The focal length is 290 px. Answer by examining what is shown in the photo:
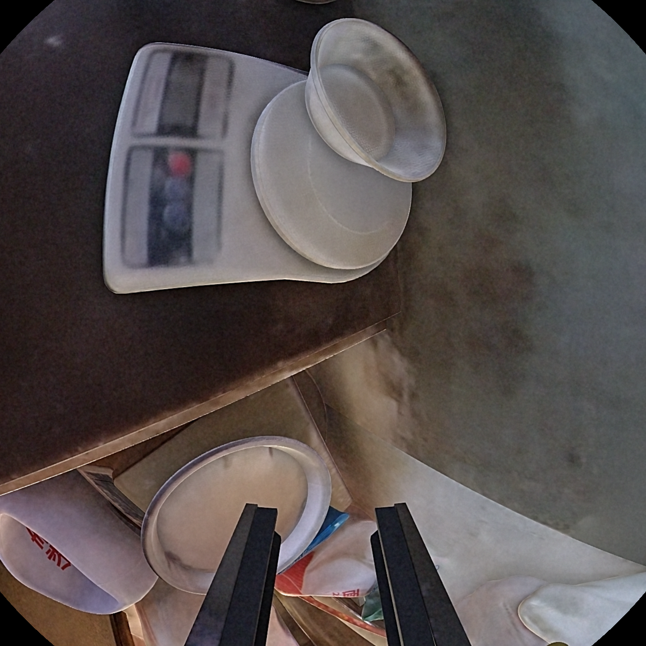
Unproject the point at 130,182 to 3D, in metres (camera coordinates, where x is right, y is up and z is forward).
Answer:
(-0.099, 0.072, 0.114)

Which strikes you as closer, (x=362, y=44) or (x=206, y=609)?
(x=206, y=609)

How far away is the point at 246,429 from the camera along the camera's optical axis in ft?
0.93

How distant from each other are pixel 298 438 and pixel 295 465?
0.06 m

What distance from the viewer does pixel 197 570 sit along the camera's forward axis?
0.20 metres

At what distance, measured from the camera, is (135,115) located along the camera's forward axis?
0.342 feet

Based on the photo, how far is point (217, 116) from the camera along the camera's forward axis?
0.420ft

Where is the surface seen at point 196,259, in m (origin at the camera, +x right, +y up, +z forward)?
(-0.068, 0.034, 0.142)

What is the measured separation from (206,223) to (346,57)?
0.15 m

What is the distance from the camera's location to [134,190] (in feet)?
0.38

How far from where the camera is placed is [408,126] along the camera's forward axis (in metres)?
0.18

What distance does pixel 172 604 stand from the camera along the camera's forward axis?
0.28m

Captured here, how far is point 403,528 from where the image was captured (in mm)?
78

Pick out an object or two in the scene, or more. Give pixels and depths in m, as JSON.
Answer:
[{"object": "kitchen scale", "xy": [240, 187], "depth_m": 0.146}, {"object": "small white container", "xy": [370, 75], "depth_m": 0.162}, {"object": "long reddish strip", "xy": [336, 613], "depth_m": 0.588}]

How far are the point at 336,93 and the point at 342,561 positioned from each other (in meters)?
0.67

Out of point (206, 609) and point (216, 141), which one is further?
point (216, 141)

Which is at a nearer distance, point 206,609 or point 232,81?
point 206,609
